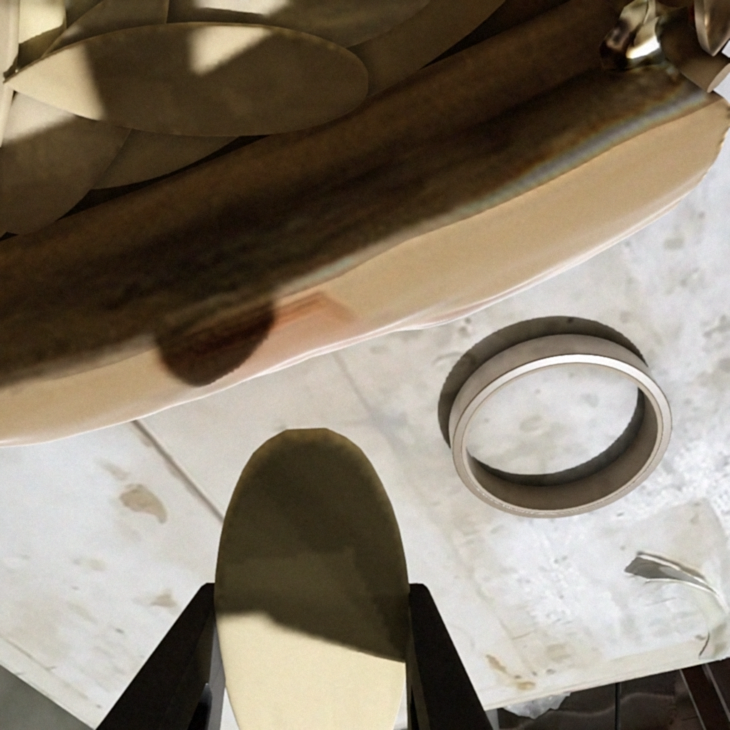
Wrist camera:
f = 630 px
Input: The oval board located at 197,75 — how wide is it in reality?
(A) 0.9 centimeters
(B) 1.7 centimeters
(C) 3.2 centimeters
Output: C
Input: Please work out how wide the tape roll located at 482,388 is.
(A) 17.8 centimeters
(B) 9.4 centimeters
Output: B
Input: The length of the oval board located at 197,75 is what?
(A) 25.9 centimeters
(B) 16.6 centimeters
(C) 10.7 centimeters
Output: C
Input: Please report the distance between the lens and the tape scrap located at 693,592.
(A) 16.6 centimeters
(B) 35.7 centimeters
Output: B
